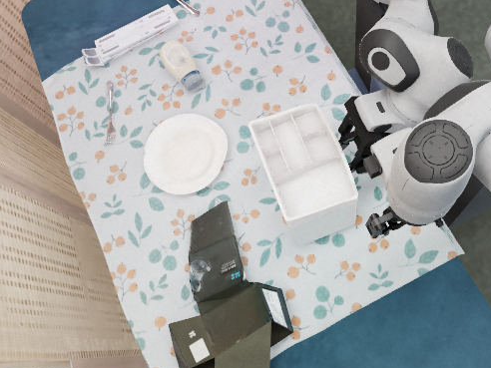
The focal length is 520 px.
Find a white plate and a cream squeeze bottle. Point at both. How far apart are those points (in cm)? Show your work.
White plate: pixel (174, 166), depth ≈ 124.8 cm
Cream squeeze bottle: pixel (174, 55), depth ≈ 129.9 cm
Gap across the image ≈ 27.6 cm
Depth gap = 129.9 − 124.8 = 5.1 cm
Straight-line distance = √(gap across the image² + depth gap²) = √(27.6² + 5.1²) = 28.1 cm
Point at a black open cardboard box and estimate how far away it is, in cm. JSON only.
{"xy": [242, 353], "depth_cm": 101.9}
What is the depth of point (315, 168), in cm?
100.4
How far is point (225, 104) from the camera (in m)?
1.291
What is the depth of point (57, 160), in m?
1.775
